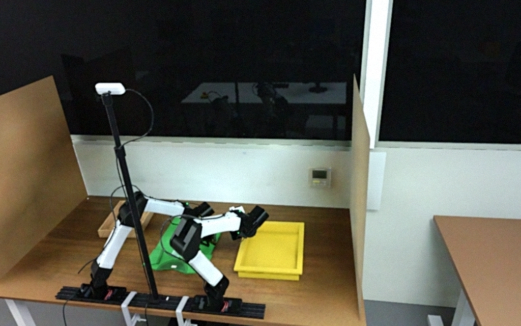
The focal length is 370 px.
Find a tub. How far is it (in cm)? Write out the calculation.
Location: (254, 257)
Edge pixels: (239, 248), (302, 251)
Size in the image = √((302 − 239)² + (251 − 248)²) = 63 px
Physical size ≈ 29.2 cm
Depth = focal length × physical size ÷ size in the image = 370 × 29.2 ÷ 63 = 171.5 cm
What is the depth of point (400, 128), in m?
1.870
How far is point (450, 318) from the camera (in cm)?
227.1
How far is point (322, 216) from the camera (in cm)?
201.7
